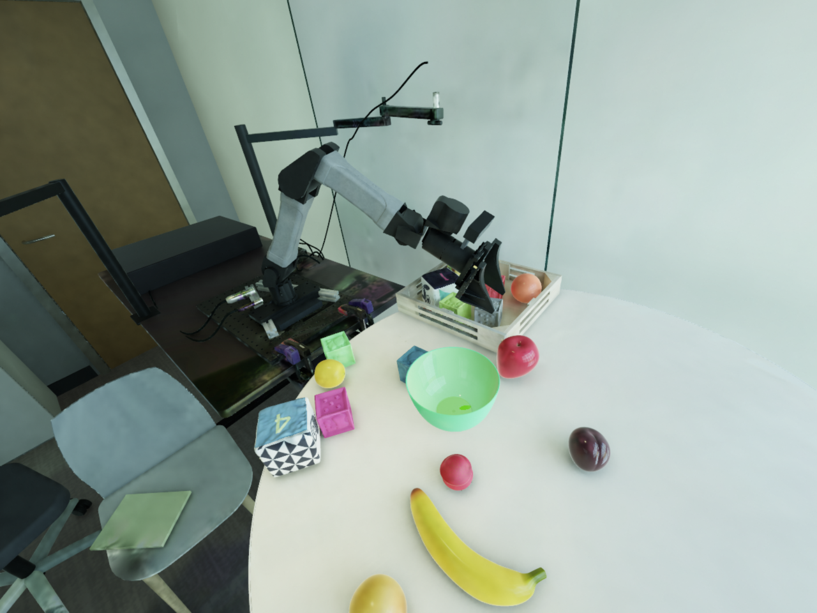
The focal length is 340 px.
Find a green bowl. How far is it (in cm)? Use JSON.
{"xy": [445, 388], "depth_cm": 63.8}
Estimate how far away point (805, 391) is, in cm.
56.4
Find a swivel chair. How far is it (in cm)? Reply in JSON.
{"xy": [22, 510], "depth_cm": 117.6}
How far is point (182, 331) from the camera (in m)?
0.981
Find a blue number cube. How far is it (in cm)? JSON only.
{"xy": [293, 444], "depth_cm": 50.3}
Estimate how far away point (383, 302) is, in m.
1.003
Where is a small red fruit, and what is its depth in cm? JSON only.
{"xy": [452, 470], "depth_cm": 47.3}
